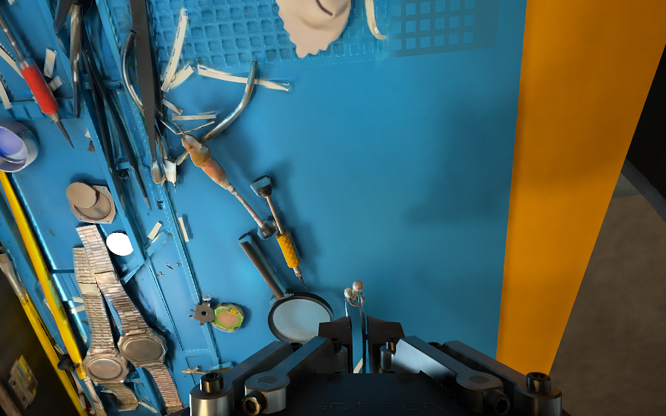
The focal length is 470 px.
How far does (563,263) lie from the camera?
0.349 metres

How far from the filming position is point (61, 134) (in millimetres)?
297

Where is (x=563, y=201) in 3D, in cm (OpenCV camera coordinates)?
(15.9, -0.5, 32.3)

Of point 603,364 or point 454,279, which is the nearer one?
point 454,279

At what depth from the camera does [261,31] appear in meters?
0.266

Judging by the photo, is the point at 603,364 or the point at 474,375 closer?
the point at 474,375

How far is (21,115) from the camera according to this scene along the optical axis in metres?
0.286

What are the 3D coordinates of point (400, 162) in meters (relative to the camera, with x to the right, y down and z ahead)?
(0.044, -0.030, 0.306)

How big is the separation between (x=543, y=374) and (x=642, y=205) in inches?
50.70

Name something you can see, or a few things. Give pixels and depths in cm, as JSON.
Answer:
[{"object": "round cap", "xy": [22, 144], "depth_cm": 29.7}, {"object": "flat black tweezers", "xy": [145, 55], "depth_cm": 26.5}, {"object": "red screwdriver", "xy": [27, 69], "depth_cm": 26.3}, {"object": "long black tweezers", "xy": [99, 97], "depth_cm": 27.5}, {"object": "long yellow stick", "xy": [11, 196], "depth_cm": 31.0}]

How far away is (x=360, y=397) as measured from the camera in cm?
12.0

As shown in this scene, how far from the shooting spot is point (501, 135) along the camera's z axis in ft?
0.975

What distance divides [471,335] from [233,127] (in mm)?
249

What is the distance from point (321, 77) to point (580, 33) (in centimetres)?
15.1

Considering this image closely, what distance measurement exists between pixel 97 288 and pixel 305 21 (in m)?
0.244

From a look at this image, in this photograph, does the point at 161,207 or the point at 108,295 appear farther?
the point at 108,295

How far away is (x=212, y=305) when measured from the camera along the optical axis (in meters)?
0.367

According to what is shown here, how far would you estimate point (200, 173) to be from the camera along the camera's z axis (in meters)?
0.310
